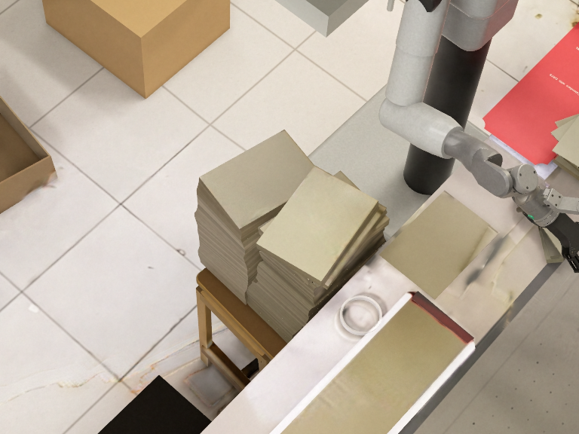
The flat beige panel near x=454, y=233 sits two hundred seventy-seven centimetres from the camera.
In camera coordinates, the beige cover near x=375, y=406 has a depth of two hundred fifty-five centimetres.
Looking through the camera, the surface at x=297, y=73 is about three hundred ninety-seven centimetres away.
Between the surface at x=191, y=288 and the surface at x=500, y=236, the one more in the foreground is the surface at x=500, y=236.
The depth of the surface at x=289, y=360 is two hundred sixty centimetres.
The camera is separated from the surface at x=121, y=406 by three hundred thirty-eight centimetres.
The surface at x=503, y=381 sits two hundred fifty-nine centimetres from the camera.
